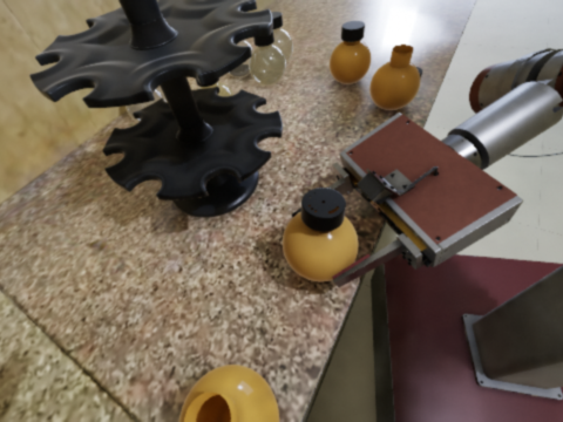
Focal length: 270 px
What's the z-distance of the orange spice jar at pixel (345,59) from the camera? That's 21.0 inches.
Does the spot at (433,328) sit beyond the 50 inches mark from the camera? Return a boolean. False
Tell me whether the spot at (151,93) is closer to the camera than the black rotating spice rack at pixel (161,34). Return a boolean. True
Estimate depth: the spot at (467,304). The spot at (467,304) sits about 33.0 inches away.
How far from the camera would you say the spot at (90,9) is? Estimated at 19.4 inches.
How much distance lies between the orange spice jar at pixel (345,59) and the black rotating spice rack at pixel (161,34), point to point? The distance is about 15.0 inches.
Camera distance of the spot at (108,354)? That's 11.7 inches.
